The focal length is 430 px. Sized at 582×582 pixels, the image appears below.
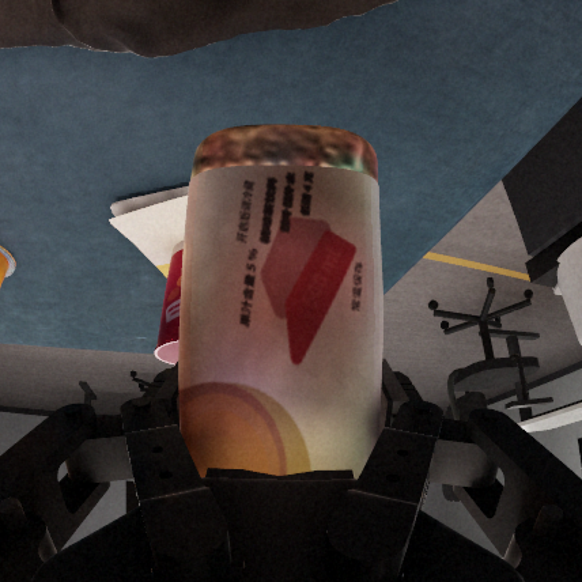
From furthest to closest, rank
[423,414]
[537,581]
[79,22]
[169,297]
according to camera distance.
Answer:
[169,297] > [79,22] > [423,414] > [537,581]

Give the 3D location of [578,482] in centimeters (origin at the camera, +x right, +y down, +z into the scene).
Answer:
(6.2, 4.0, 7.1)

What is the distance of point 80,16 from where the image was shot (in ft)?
0.518

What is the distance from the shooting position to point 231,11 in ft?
0.555

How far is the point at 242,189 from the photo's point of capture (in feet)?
0.371

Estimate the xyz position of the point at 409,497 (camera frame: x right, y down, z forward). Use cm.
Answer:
(2.0, 3.5, 6.6)

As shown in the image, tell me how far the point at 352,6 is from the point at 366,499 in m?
0.194

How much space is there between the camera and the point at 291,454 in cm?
10.4

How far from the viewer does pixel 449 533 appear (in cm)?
6.3

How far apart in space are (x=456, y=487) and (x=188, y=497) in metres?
0.079

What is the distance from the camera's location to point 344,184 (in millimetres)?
115

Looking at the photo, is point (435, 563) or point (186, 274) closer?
point (435, 563)

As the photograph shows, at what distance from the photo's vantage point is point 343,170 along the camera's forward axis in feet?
0.377

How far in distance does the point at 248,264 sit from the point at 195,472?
0.055 m

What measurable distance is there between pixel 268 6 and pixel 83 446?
0.189m

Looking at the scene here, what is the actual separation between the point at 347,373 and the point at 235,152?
67mm

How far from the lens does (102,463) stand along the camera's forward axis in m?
0.100

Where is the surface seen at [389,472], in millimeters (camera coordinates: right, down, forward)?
(18, 33, 73)

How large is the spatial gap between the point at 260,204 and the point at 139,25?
131 mm

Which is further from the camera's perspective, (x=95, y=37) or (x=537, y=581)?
(x=95, y=37)

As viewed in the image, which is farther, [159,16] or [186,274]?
[159,16]

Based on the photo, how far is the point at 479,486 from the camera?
0.327 ft

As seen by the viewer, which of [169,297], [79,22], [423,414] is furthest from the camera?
[169,297]
